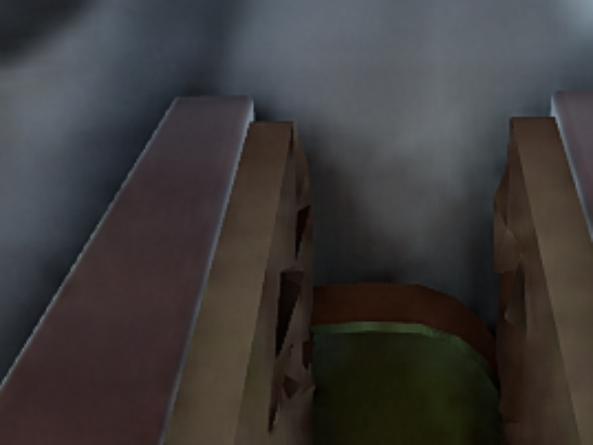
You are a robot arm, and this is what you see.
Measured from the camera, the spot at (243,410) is 4.4 cm away.
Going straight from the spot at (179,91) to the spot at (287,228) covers 1.1 cm.
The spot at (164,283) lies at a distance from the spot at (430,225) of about 2.3 cm.
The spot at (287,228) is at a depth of 6.1 cm.
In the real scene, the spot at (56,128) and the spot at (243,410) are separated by 2.9 cm, point to point.
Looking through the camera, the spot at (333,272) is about 7.2 cm away.
